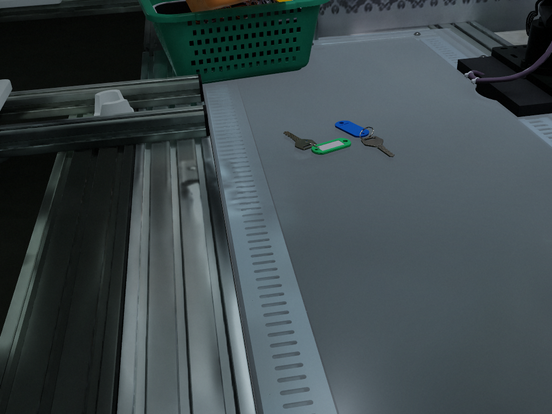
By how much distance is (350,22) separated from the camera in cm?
108.7

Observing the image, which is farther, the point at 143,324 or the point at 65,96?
the point at 65,96

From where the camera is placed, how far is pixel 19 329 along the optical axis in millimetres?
489

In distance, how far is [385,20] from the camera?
1.095 meters

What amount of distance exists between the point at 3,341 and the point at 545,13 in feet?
2.396

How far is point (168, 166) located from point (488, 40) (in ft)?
2.023

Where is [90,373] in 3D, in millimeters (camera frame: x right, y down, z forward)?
(-134, 120, 446)

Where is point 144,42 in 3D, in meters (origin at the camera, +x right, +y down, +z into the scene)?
(-0.233, -0.291, 1.100)

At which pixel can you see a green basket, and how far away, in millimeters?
(179, 49), 852 millimeters

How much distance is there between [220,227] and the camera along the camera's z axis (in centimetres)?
58.7

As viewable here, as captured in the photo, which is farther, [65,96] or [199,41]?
[199,41]

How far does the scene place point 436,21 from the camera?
3.647ft

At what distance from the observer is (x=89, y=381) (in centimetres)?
44.0

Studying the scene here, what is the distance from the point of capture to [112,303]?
1.638ft

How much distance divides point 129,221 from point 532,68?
0.512 m

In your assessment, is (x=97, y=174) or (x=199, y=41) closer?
(x=97, y=174)

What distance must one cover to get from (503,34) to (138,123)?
26.08 inches

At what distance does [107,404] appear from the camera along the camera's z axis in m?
0.412
